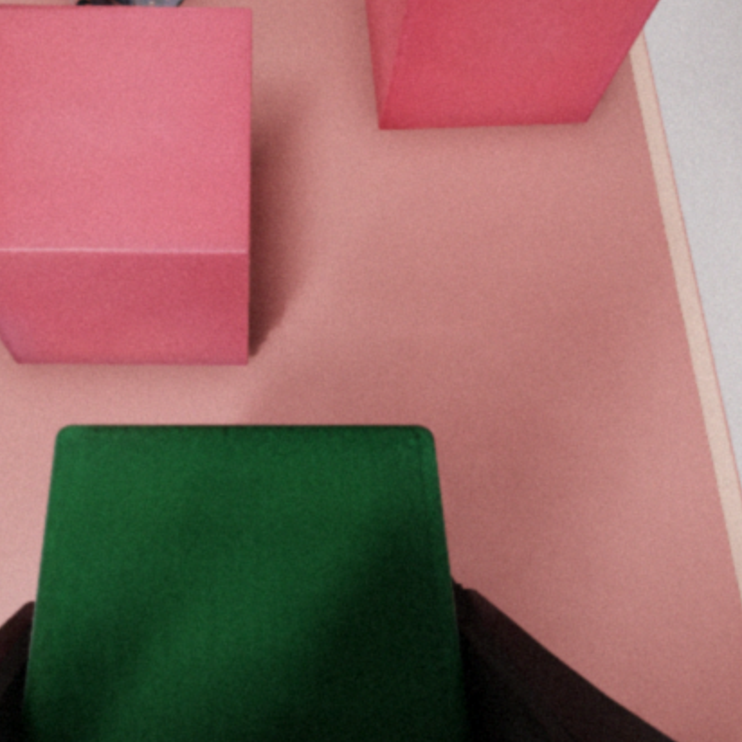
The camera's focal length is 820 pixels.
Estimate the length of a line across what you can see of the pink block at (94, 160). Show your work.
Actual size ≈ 8.0 cm
Opposite edges: (91, 363), (97, 5)
Size in the image = √((97 − 91)² + (363 − 5)²) = 358 px
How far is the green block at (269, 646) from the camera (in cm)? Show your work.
Actual size ≈ 4.8 cm
Opposite edges: (29, 646), (458, 646)
Size in the image = 458 − 29 = 429 px
Distance = focal length × actual size / size in the image = 820 × 4.8 / 429 = 9.2 cm
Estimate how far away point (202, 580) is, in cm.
9.4
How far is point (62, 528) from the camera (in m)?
0.097
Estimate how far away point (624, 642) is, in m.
0.187
